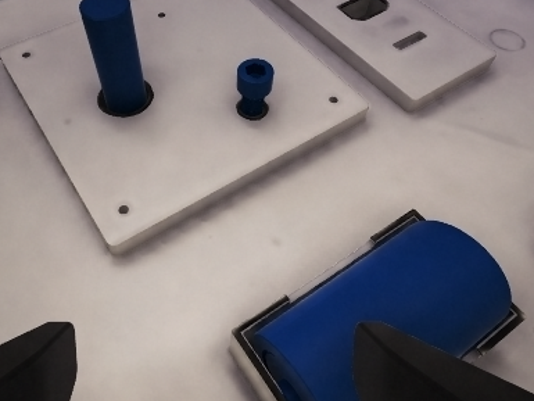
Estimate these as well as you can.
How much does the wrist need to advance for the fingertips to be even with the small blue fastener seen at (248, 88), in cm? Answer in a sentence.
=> To be level with the small blue fastener seen at (248, 88), the gripper must still advance 8.9 cm.
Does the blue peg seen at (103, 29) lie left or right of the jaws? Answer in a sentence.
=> From the hand's current position, the blue peg seen at (103, 29) is to the left.
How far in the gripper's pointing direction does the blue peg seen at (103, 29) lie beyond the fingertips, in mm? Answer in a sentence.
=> Projected onto the approach axis, the distance from the fingertips to the blue peg seen at (103, 29) comes to 77 mm.
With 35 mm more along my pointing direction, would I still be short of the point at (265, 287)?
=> yes
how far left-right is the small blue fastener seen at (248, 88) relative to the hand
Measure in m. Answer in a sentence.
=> Taken left-right from the claw, the small blue fastener seen at (248, 88) is located 0.012 m to the right.
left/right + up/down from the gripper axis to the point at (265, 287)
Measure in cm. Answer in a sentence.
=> The gripper should go 1.6 cm to the right and 1.6 cm down.
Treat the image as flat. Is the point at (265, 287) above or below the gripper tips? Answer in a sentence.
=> In the image, the point at (265, 287) is above the gripper tips.
